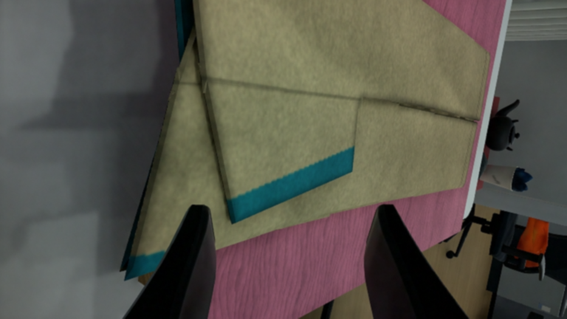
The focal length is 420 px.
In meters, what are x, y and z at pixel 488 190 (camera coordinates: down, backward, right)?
(0.127, -1.680, 0.828)

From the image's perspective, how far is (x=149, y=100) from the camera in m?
0.245

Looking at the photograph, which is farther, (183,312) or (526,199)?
(526,199)

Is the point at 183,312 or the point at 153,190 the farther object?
the point at 153,190

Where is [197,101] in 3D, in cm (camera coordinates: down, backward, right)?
(-2.4, -17.1, -3.5)

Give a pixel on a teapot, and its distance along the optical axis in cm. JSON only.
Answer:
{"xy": [501, 122], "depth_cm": 141.1}

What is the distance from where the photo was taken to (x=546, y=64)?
4.999ft

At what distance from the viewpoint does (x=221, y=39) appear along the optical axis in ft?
0.552

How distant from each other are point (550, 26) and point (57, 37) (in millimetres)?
1375

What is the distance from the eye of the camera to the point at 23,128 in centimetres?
19.8

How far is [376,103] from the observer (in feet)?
0.941

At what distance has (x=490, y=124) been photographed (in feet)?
4.695

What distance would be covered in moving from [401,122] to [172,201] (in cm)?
21.2

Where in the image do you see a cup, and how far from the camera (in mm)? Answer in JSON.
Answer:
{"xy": [492, 174], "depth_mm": 1470}

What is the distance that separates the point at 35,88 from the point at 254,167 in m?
0.111

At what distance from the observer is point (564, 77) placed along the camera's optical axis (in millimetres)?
1492

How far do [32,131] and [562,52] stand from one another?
1.749m

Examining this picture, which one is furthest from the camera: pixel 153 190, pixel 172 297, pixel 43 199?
pixel 43 199

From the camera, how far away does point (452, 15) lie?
0.385 metres
